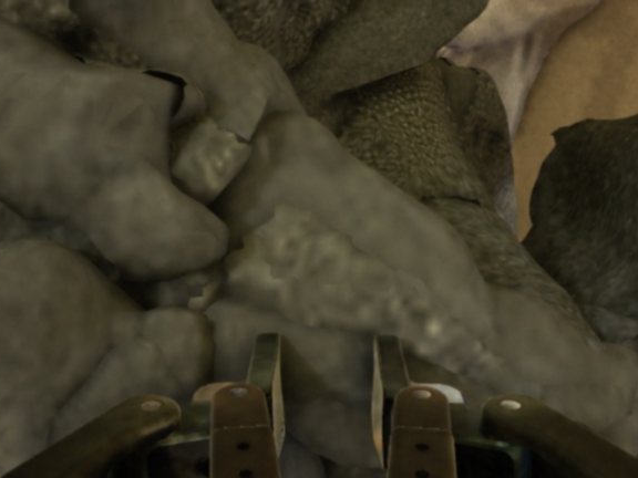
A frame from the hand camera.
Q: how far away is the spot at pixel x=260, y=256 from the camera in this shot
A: Around 21.6 cm.
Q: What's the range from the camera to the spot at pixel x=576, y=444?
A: Around 14.6 cm.
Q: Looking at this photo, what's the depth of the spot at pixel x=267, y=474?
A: Around 12.9 cm.
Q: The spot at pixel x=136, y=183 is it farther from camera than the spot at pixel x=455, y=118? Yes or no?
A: No.
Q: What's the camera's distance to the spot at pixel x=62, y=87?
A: Around 18.6 cm.
